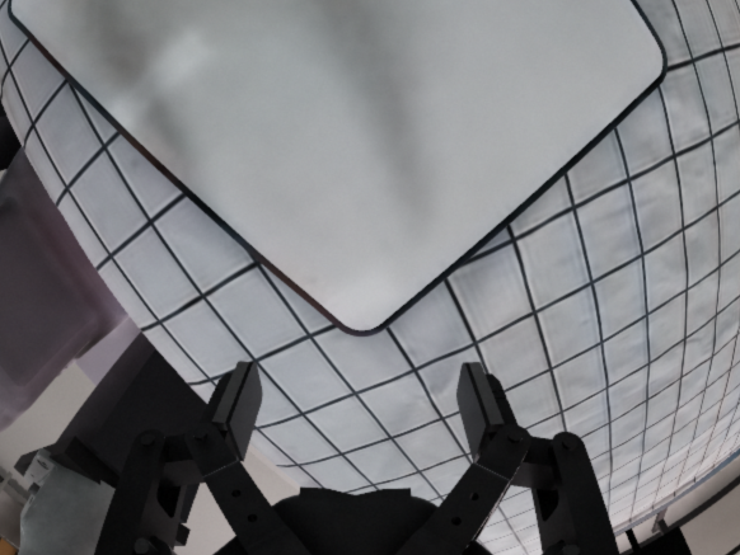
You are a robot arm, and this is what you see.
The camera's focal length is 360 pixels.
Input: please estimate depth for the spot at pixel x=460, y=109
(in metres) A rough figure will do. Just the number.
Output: 0.14
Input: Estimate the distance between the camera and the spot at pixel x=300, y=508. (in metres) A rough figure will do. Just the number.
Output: 0.08
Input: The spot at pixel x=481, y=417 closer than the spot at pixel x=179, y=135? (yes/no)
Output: yes
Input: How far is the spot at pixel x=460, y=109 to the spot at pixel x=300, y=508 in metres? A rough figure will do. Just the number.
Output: 0.15
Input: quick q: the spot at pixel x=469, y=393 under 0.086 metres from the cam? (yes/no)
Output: no
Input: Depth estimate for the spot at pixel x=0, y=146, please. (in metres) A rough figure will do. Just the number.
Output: 0.28
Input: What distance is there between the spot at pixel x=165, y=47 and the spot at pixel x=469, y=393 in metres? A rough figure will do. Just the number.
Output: 0.19
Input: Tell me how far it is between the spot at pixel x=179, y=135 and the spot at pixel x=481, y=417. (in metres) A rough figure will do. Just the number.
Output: 0.17
